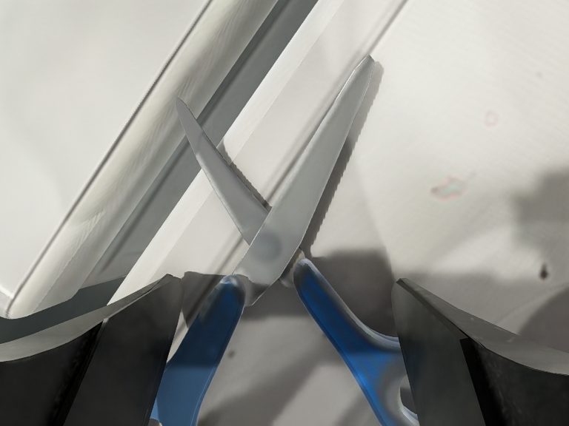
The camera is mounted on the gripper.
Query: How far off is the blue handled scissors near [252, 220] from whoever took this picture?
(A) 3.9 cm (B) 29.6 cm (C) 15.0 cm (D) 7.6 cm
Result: C
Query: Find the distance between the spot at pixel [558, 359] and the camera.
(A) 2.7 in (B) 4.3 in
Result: A
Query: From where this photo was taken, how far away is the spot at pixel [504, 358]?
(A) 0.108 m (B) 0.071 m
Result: B
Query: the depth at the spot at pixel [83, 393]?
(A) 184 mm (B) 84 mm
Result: B
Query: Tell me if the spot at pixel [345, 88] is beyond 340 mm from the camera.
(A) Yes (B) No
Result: B
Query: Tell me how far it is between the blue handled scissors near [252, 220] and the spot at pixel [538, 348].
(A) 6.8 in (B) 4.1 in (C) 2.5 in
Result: B
